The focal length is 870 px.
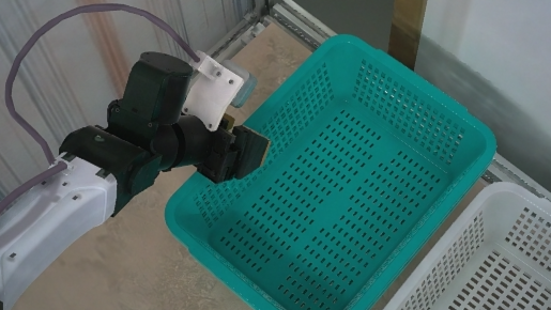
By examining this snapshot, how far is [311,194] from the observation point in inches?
45.36

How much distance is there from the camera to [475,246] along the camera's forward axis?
43.16 inches

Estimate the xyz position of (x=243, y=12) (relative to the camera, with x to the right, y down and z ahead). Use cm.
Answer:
(-5.0, -22.2, 135.7)

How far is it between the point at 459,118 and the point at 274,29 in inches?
13.37

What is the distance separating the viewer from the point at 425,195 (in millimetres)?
1146

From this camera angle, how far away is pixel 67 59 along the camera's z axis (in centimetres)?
109.4

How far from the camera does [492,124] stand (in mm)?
1267

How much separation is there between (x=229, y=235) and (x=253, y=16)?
38.4 cm

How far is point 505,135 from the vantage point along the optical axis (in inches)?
49.66

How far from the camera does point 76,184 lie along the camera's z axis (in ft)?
2.647

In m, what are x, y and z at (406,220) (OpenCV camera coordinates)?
(0.169, 0.085, 1.130)

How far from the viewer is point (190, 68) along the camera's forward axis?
0.914m

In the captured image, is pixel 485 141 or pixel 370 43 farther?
pixel 370 43

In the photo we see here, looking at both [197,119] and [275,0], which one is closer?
[197,119]

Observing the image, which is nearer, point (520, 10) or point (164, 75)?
point (164, 75)

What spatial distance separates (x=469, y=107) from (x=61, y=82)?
0.583 meters
